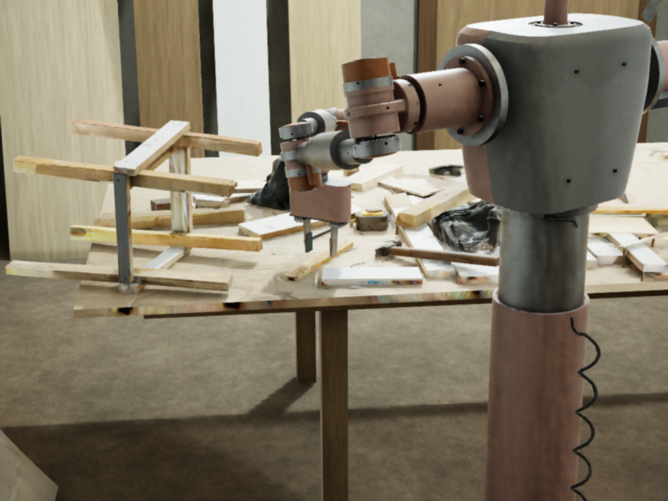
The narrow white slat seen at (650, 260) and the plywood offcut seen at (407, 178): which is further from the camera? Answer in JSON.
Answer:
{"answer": "plywood offcut"}
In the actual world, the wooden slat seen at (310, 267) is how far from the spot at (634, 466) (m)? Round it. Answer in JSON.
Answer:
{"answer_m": 1.2}
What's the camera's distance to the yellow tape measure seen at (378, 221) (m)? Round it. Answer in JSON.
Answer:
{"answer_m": 2.7}
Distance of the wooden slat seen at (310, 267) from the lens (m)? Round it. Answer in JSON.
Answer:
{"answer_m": 2.4}
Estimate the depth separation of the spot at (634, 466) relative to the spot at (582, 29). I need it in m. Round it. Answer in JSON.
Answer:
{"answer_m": 1.2}
